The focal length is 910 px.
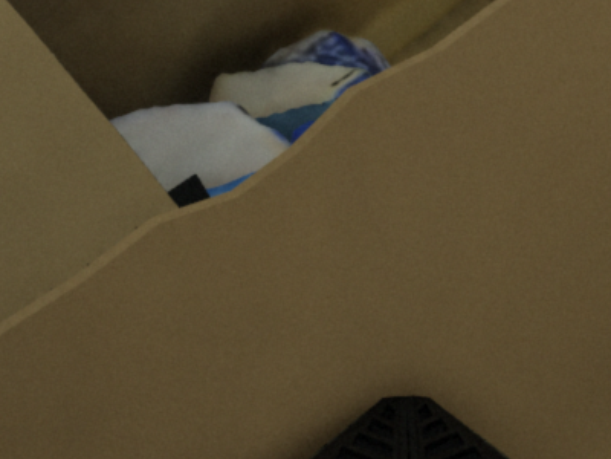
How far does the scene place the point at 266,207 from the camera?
0.478 ft

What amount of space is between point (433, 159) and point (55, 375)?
7.0 cm

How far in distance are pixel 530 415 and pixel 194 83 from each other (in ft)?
1.257

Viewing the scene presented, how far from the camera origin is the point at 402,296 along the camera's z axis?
0.528ft

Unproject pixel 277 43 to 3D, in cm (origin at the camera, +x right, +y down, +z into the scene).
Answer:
(-1.7, -11.3, 55.0)

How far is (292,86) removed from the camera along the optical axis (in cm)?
50.8

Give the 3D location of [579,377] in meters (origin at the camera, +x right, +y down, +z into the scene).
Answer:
(0.059, 0.032, 0.192)

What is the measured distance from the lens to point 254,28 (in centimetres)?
53.1

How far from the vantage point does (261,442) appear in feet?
0.518

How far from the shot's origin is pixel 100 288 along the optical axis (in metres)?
0.139

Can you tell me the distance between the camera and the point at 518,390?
18.3 centimetres

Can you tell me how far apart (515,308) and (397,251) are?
3.2 centimetres

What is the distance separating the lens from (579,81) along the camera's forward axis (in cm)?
16.3

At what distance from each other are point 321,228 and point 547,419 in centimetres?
7.6

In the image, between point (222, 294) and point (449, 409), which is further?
point (449, 409)

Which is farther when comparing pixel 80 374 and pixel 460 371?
pixel 460 371

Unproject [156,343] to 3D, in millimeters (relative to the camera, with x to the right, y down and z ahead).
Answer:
(-23, 18, 145)

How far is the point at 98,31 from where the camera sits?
479 mm

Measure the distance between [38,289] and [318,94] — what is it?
0.275m

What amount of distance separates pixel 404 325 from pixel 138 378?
48 millimetres
